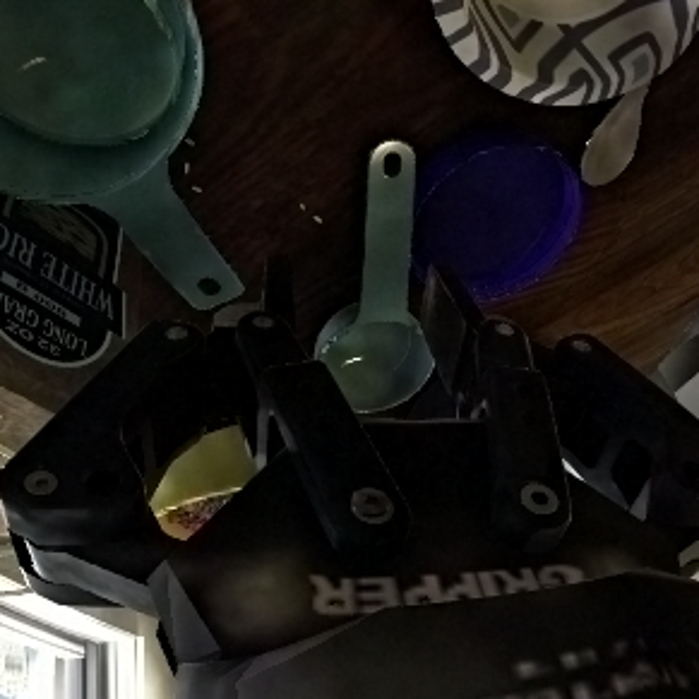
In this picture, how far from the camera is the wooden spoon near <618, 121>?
25.3 cm.
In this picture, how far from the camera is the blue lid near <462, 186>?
26.5 cm.
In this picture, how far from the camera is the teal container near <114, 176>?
17.3 cm.
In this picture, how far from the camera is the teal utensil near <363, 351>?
32.7 cm.
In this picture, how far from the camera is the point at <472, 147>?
23.9 cm.
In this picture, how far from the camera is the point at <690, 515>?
9.2 cm.
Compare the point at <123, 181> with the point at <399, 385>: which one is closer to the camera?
The point at <123, 181>.
